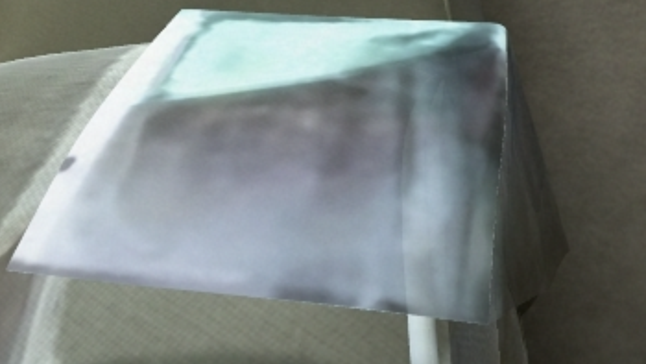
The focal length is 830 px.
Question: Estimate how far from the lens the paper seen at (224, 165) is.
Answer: 8.3 inches

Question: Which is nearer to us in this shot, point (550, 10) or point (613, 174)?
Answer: Point (613, 174)

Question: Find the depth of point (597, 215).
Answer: 44.2 inches

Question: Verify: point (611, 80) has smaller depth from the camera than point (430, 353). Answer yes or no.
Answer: No

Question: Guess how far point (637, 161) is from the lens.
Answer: 46.4 inches

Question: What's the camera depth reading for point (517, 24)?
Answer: 59.3 inches

